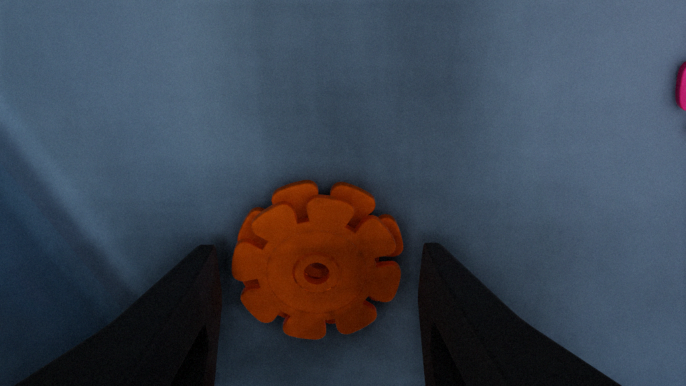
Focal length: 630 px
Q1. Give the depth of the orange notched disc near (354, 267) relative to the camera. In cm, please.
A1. 12.1 cm

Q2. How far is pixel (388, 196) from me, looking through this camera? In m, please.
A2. 0.118 m

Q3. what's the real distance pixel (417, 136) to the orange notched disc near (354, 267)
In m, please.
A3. 0.028 m

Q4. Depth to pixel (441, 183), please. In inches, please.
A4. 4.6 in

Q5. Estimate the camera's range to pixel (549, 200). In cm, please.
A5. 12.0 cm

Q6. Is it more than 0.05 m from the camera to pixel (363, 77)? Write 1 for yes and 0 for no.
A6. 1

